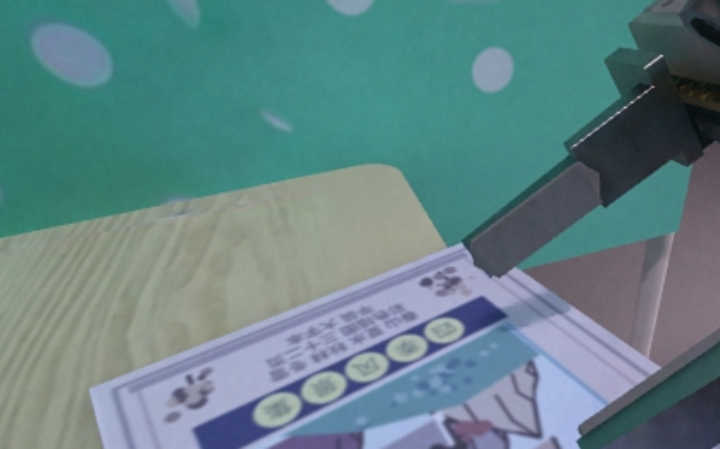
<question>Checking: how far is the surface at (x=627, y=448) from my camera right now in cm?</question>
<answer>7.8 cm.</answer>
<question>The surface at (x=700, y=310) to the surface at (x=614, y=324), how far in cm?</question>
<answer>22.8 cm.</answer>
<question>Please report the distance between the lens and the surface at (x=614, y=324). Give it in cm.</question>
<answer>119.2 cm.</answer>
<question>depth from camera for the surface at (x=634, y=406)
Give it in cm.</question>
<answer>7.9 cm.</answer>
<question>Under 40 cm from the camera, the surface at (x=181, y=269)?</question>
<answer>Yes.</answer>
<question>Is distance camera to the surface at (x=703, y=224) smaller than 80 cm?</question>
<answer>No.</answer>
<question>Quick one: depth of the surface at (x=700, y=310) in cm?</question>
<answer>117.4 cm.</answer>
